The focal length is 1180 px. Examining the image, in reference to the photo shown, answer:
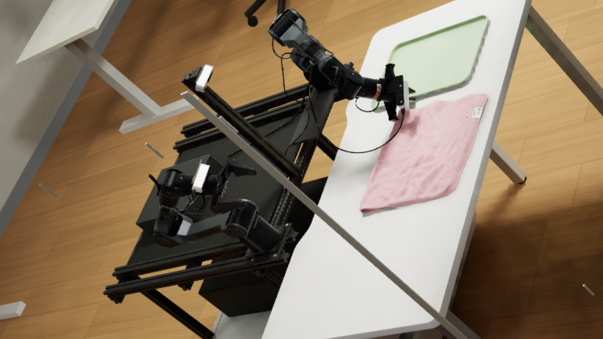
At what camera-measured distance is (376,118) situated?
3.442 metres

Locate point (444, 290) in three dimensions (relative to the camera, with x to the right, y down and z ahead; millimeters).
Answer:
(334, 284, 2763)

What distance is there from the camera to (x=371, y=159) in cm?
332.4

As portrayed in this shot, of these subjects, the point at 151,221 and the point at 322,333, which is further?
the point at 151,221

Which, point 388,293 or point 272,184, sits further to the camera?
point 272,184

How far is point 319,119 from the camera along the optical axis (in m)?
3.550

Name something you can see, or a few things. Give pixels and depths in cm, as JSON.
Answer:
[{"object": "pink towel", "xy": [447, 130], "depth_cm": 313.5}, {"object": "green tray", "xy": [432, 65], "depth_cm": 340.7}]

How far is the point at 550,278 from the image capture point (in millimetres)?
3657

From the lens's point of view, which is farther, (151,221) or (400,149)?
(151,221)

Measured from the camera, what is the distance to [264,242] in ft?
10.708

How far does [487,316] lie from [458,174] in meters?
0.902

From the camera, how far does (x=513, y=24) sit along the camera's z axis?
10.679 ft

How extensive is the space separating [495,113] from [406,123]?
309 millimetres

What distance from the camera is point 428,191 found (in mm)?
3023

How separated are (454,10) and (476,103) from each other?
1.625 feet

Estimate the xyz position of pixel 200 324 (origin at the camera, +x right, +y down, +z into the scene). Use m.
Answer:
(-0.347, 0.534, 4.064)

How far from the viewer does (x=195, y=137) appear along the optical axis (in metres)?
4.105

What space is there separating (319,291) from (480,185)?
513 mm
